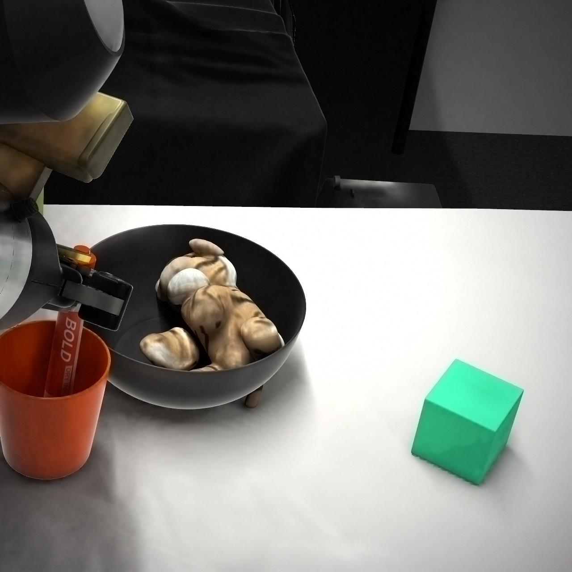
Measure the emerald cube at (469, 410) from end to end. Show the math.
Real size ~ 7.4 cm
Edge pixels: (443, 468), (487, 373)
Size in the image = sqrt((487 - 443)**2 + (468 - 373)**2) = 105 px
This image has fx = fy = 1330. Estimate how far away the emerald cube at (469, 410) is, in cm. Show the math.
Depth = focal length * real size / size in the image = 1330 * 7.4 / 105 = 93.7 cm
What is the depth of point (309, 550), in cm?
85.4
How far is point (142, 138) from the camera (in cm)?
116.5
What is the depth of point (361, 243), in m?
1.14
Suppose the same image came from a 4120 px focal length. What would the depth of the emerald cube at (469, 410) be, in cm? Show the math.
Depth = focal length * real size / size in the image = 4120 * 7.4 / 105 = 290.4 cm
